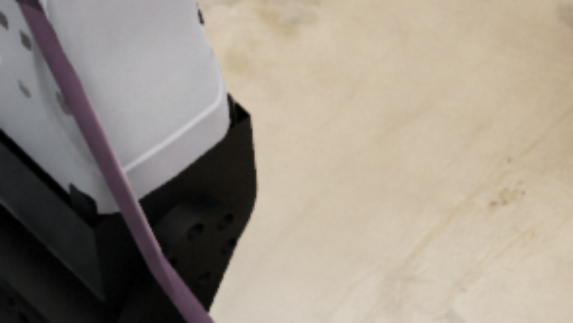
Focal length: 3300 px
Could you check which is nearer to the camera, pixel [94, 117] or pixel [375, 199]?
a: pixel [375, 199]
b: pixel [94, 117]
b
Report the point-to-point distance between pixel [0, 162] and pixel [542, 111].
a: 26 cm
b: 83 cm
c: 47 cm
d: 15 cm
a
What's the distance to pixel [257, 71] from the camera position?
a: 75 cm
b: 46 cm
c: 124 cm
c
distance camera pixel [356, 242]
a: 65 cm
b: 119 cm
b
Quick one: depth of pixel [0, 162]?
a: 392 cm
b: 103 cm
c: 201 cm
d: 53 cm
b
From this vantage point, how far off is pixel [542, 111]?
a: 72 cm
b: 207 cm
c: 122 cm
c
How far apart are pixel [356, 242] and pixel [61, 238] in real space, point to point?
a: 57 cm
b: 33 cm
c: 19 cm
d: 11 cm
c
